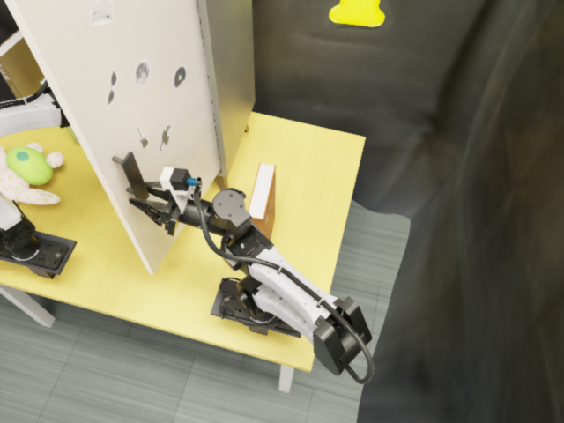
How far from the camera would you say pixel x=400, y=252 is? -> About 2.24 m
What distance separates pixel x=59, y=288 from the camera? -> About 1.31 m
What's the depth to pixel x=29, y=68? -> About 1.51 m
